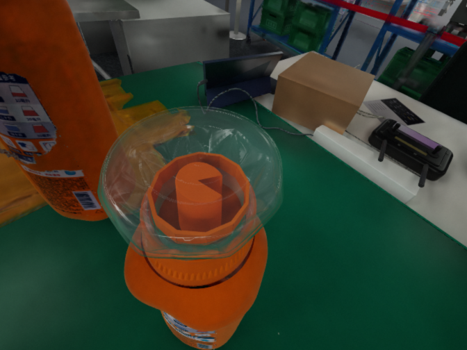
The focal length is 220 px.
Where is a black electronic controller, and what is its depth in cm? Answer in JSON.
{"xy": [427, 150], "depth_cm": 58.2}
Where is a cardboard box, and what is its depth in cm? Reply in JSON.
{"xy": [320, 101], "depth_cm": 54.8}
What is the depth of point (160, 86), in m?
0.624
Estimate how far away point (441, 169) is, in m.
0.547
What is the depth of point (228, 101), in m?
0.614
